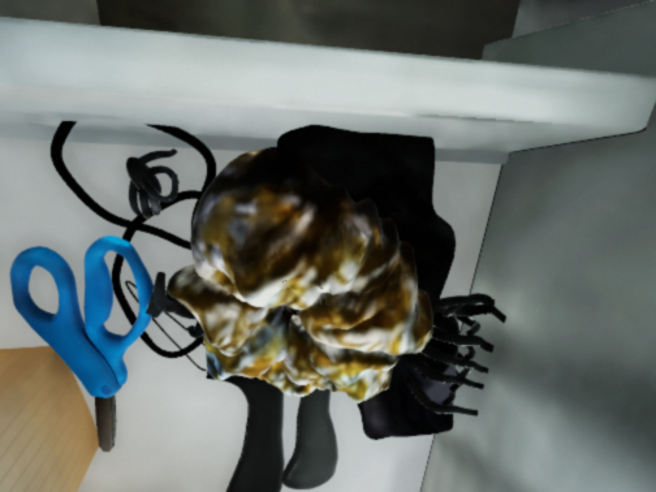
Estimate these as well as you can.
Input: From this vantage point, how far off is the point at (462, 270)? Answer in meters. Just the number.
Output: 0.203
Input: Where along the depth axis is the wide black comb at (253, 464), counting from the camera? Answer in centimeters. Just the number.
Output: 22.3
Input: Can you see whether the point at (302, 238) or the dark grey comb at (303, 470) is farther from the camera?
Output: dark grey comb at (303, 470)
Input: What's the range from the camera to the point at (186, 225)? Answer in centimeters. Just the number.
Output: 17.5
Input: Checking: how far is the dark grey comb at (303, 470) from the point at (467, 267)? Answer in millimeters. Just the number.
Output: 164
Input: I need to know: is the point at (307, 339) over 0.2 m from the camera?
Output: No
